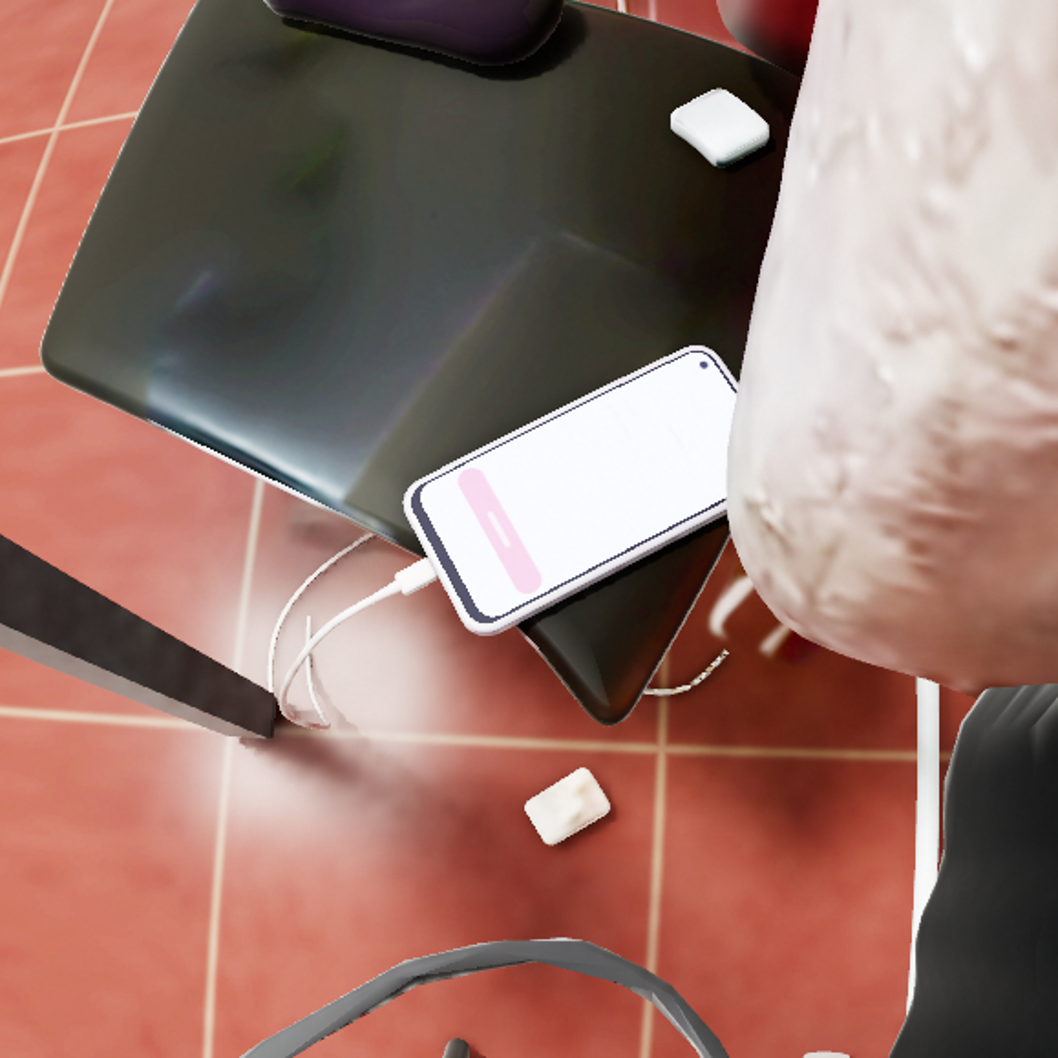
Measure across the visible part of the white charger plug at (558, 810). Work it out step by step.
Actual size ≈ 6.3 cm
Edges: (535, 825), (599, 787)
Size in pixels = √((599 − 535)² + (825 − 787)²) = 74 px
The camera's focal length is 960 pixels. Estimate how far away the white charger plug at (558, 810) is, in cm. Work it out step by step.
Depth = focal length × actual size / size in pixels = 960 × 6.3 / 74 = 81.7 cm
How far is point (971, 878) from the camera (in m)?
0.298
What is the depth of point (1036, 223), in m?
0.154
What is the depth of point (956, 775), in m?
0.317
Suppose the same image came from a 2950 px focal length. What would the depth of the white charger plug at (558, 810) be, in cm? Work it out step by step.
Depth = focal length × actual size / size in pixels = 2950 × 6.3 / 74 = 251.1 cm
